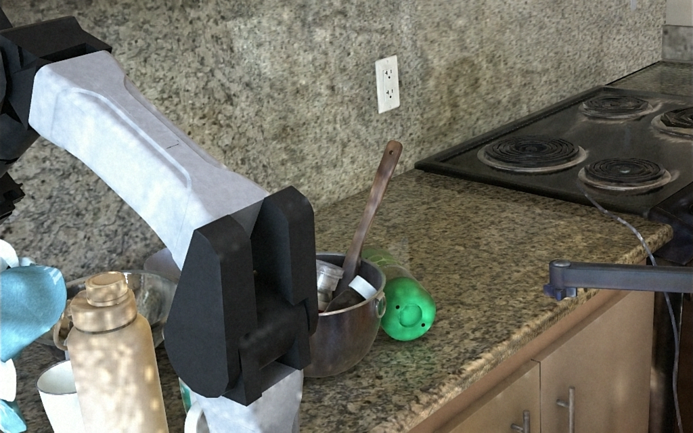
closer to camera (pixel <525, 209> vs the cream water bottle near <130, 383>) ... The cream water bottle near <130, 383>
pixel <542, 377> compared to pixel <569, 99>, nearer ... Pixel <542, 377>
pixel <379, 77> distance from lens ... 1.96 m
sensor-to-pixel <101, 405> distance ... 1.04 m
